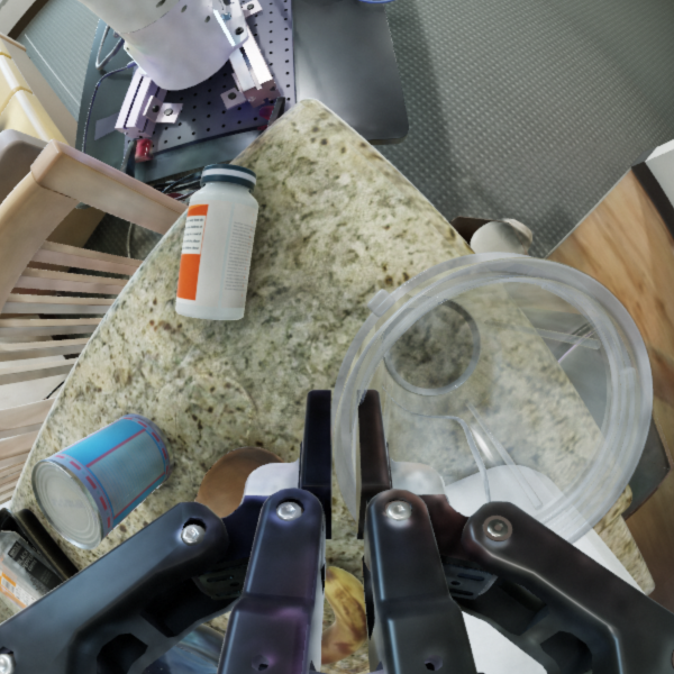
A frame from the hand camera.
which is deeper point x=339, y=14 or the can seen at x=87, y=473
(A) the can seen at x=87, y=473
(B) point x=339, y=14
(B) point x=339, y=14
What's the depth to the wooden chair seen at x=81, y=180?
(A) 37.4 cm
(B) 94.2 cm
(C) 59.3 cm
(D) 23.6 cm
(D) 23.6 cm
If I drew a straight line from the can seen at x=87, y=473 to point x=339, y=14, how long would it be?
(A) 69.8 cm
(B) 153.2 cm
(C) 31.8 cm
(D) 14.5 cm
(A) 69.8 cm
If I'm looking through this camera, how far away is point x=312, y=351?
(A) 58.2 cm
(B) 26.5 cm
(B) 26.5 cm
